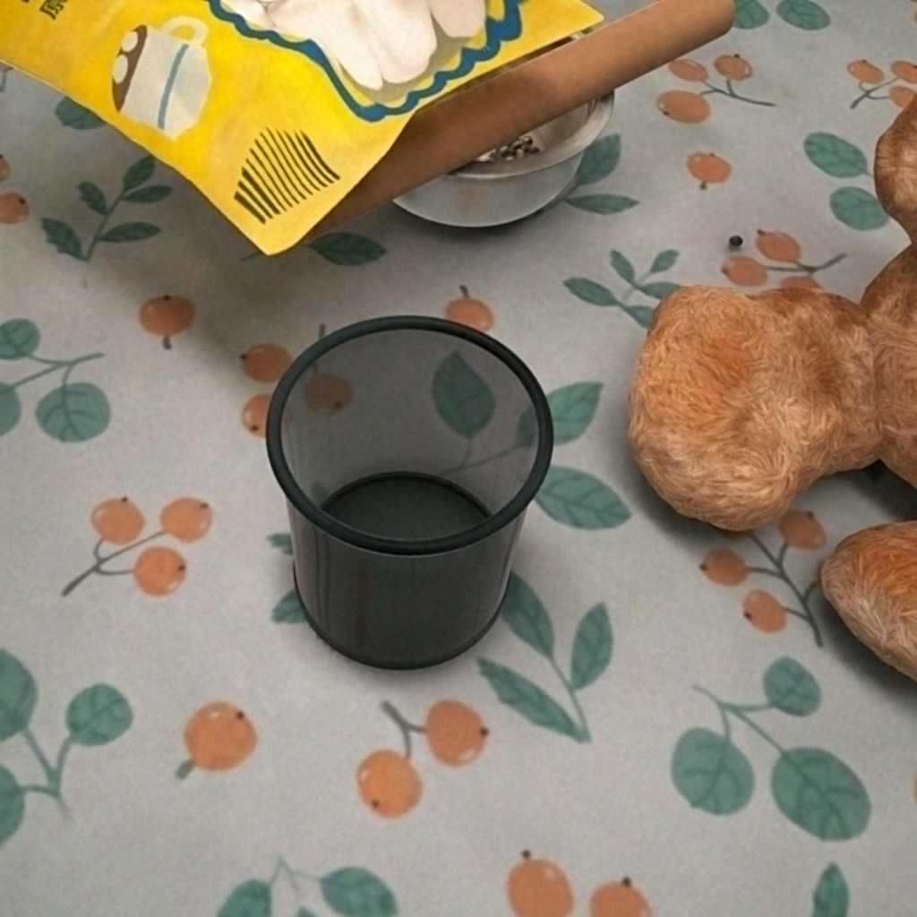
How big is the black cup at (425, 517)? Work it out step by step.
Actual span ≈ 12.8 cm
Opposite edges: (385, 316), (454, 657)
Apparent span = √((454 - 385)² + (657 - 316)²) = 348 px
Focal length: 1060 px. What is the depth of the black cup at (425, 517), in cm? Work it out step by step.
Distance from the camera = focal length · actual span / apparent span = 1060 · 12.8 / 348 = 39.0 cm
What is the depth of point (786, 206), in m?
0.551
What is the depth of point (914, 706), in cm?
40.4
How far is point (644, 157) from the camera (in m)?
0.564
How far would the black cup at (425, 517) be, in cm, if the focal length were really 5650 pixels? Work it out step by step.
Distance from the camera = focal length · actual span / apparent span = 5650 · 12.8 / 348 = 207.8 cm
